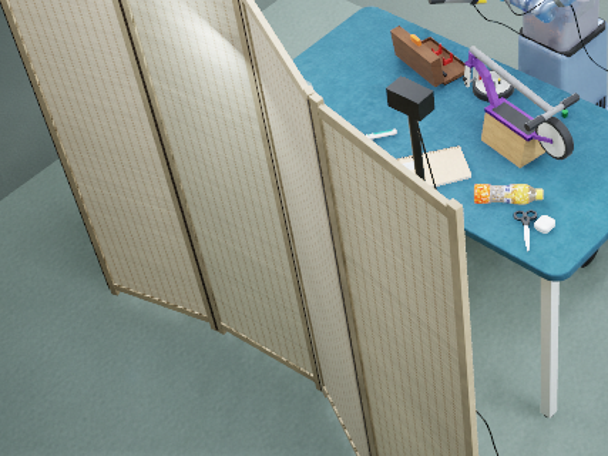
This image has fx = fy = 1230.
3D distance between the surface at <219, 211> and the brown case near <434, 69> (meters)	0.86
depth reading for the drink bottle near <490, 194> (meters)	3.72
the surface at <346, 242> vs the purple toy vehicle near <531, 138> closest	surface at <346, 242>
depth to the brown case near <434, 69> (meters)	4.10
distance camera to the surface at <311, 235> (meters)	3.42
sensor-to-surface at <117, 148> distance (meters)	4.09
